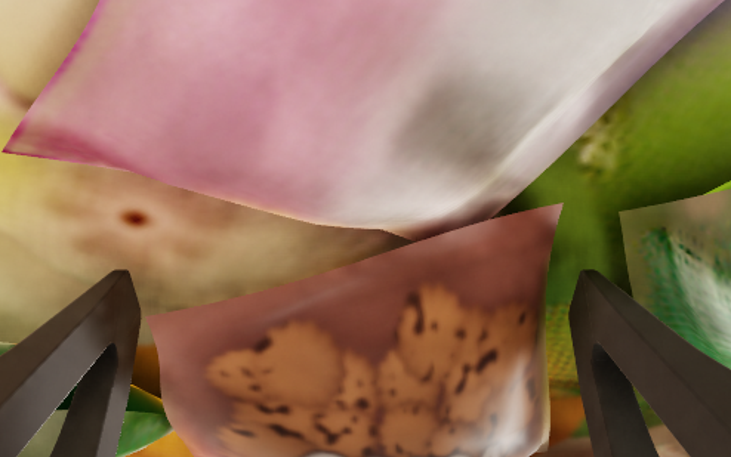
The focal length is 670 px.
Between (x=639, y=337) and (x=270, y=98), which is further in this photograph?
(x=639, y=337)

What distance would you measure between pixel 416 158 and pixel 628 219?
4.5cm

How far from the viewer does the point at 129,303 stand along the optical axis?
5.36 inches

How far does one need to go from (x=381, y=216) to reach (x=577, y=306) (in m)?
0.055

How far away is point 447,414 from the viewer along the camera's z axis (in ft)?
0.417

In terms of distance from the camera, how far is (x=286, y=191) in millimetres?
100

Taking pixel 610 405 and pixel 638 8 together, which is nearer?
pixel 638 8

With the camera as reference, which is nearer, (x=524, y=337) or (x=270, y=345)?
(x=270, y=345)

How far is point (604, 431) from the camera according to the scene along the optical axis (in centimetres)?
12.6

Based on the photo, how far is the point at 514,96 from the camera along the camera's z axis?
90 mm

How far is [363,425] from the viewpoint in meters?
0.121

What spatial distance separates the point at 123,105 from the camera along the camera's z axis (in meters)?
0.088

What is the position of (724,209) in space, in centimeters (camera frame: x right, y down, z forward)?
(5.7, -0.3, 10.8)

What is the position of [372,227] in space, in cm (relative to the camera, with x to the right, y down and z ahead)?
(0.1, 0.0, 11.4)

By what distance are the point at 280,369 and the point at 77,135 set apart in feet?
0.158

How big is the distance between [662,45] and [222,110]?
64 mm

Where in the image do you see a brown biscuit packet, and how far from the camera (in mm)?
[419, 333], 120 mm

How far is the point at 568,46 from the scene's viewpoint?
0.087 metres
